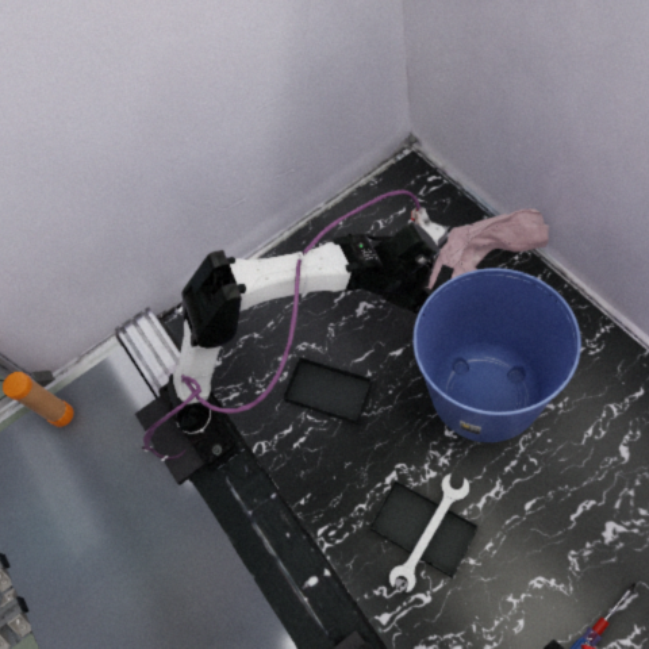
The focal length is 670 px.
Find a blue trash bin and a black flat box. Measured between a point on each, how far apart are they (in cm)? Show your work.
Blue trash bin: at (487, 387), depth: about 126.3 cm
Black flat box: at (342, 398), depth: about 131.4 cm
Gap across the image: about 26.9 cm
Depth gap = 131.4 - 126.3 = 5.1 cm
Distance = sqrt(gap across the image^2 + depth gap^2) = sqrt(26.9^2 + 5.1^2) = 27.4 cm
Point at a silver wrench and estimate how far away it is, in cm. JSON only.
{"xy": [463, 492], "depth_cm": 116.2}
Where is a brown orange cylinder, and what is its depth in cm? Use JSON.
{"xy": [15, 384], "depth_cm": 125.3}
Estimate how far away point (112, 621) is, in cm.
120.9
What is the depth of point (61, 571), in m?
1.268
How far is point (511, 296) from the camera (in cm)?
112.9
